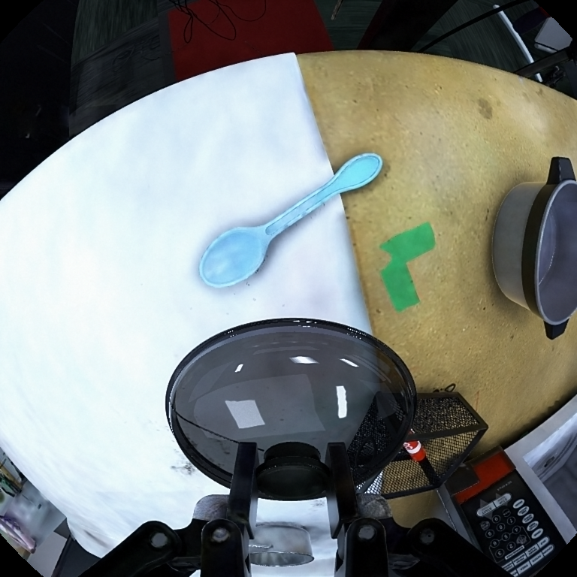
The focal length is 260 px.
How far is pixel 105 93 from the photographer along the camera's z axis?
0.683m

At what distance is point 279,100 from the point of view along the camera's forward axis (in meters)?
0.146

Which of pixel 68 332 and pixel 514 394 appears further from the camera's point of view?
pixel 514 394

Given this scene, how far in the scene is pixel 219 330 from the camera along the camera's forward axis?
0.196 m

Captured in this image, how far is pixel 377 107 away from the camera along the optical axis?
0.492ft

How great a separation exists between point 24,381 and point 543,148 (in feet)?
2.342

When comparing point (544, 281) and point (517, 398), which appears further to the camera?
point (517, 398)

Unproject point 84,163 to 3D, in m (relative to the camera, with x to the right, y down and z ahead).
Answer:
(-0.169, -0.104, 0.152)

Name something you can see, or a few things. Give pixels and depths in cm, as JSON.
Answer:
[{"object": "pot lid", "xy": [220, 384], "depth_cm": 8.7}, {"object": "black mesh basket", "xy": [437, 433], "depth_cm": 16.2}]

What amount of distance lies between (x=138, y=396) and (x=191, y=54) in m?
1.125

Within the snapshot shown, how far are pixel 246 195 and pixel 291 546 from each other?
1.528 ft

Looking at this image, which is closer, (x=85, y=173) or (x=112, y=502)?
(x=85, y=173)

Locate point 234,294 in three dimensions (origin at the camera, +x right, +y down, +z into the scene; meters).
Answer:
(-0.040, 0.004, 0.187)

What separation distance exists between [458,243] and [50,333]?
40.9 cm

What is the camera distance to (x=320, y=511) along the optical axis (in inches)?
11.42

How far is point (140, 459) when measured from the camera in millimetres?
252

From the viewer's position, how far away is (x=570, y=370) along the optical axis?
9.53 inches

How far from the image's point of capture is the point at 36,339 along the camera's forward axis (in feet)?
0.657
